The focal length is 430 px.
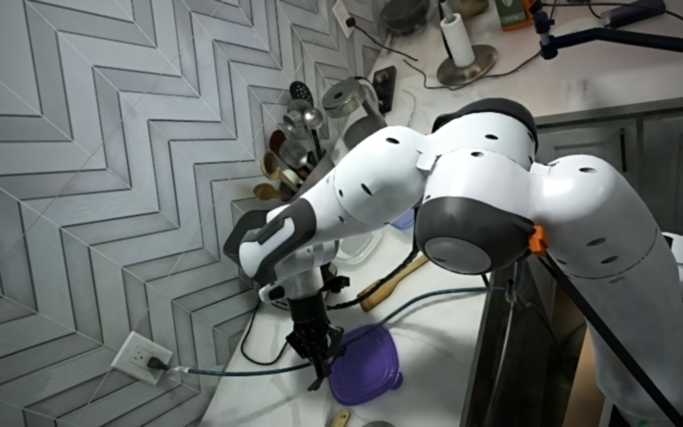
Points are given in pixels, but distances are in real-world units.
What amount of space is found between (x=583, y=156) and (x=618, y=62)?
3.047 feet

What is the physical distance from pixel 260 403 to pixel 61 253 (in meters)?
0.550

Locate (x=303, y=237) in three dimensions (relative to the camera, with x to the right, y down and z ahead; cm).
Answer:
(-5.3, 3.4, 60.9)

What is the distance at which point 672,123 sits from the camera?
1.080 m

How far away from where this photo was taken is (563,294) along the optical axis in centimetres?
176.9

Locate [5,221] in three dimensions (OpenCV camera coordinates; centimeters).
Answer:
(-59.3, 1.3, 76.7)

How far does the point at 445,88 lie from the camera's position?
145.7 cm

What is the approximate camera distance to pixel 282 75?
1340 mm

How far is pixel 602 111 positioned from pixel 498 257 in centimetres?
89.7

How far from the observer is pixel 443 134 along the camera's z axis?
0.506 meters

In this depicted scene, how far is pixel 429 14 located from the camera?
182.3cm

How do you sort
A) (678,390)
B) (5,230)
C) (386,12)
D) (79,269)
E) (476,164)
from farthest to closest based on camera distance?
1. (386,12)
2. (79,269)
3. (5,230)
4. (678,390)
5. (476,164)

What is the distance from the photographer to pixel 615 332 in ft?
1.692

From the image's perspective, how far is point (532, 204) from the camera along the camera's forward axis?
43.7 cm

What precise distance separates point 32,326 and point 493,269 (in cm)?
82.1

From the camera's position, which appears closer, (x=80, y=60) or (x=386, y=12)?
(x=80, y=60)

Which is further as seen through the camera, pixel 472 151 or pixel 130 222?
pixel 130 222
